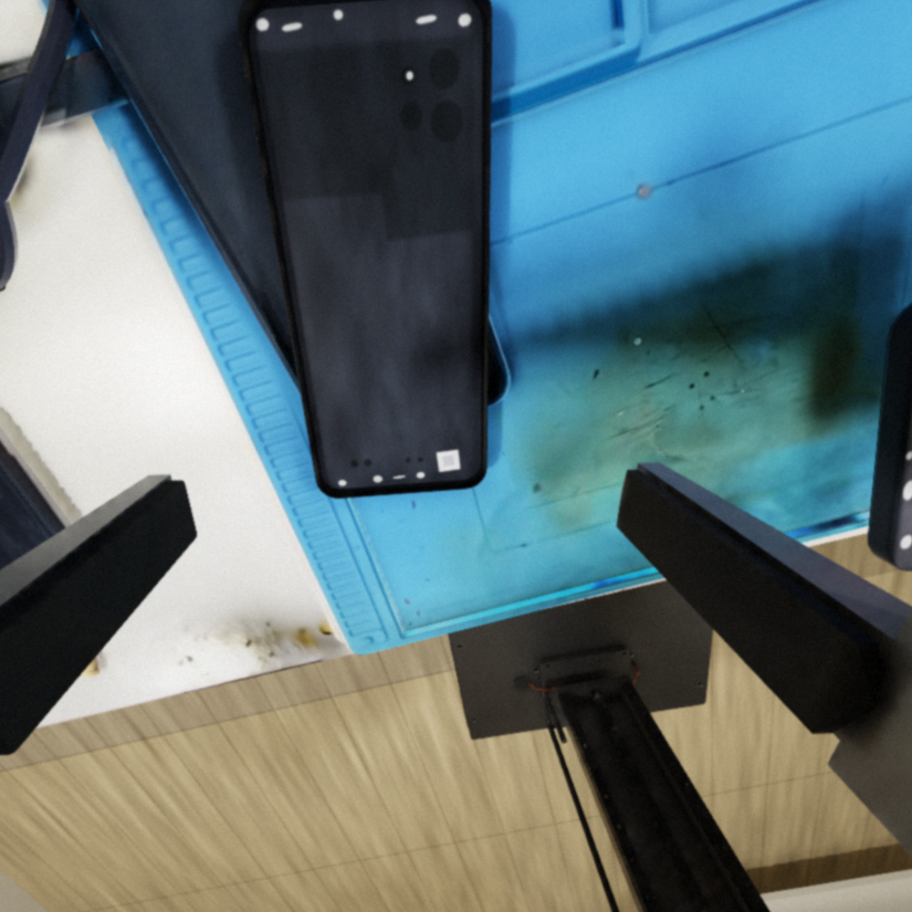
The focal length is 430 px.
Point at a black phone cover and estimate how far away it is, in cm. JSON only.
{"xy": [406, 81], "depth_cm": 13.8}
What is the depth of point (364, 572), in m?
0.226
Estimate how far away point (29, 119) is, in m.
0.140
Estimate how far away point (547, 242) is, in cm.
17.1
